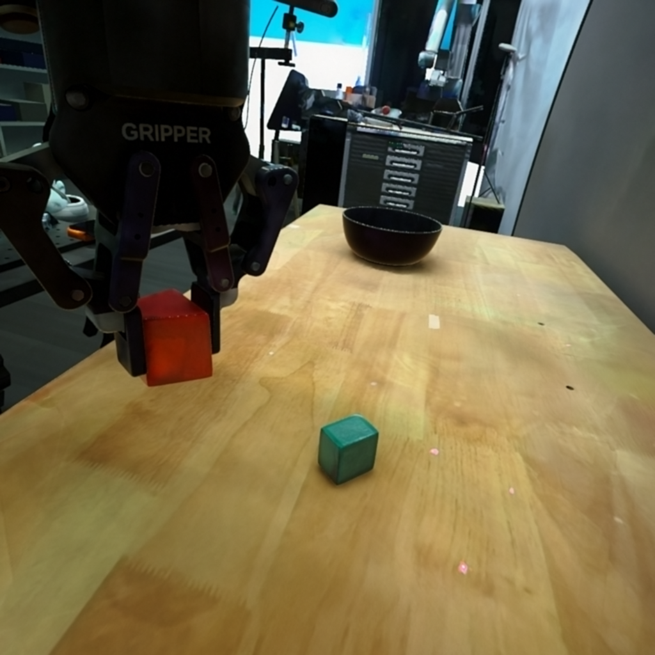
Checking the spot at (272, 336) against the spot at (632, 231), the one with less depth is the spot at (272, 336).
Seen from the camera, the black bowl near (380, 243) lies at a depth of 0.68 m.
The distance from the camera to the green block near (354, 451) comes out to 0.29 m.
